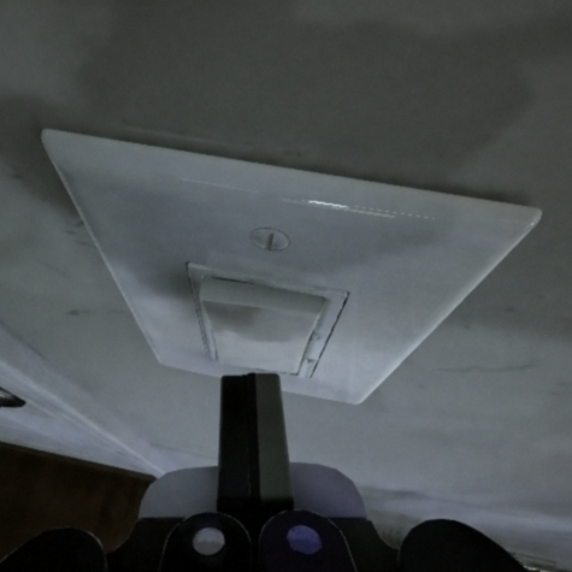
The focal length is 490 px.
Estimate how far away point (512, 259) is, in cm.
9.2
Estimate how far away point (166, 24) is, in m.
0.061
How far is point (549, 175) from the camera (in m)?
0.071
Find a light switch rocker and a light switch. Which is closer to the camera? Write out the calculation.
Light switch rocker: at (239, 312), depth ≈ 10.9 cm
Light switch: at (261, 229), depth ≈ 8.6 cm
Comparison: 8.6 < 10.9
Answer: light switch
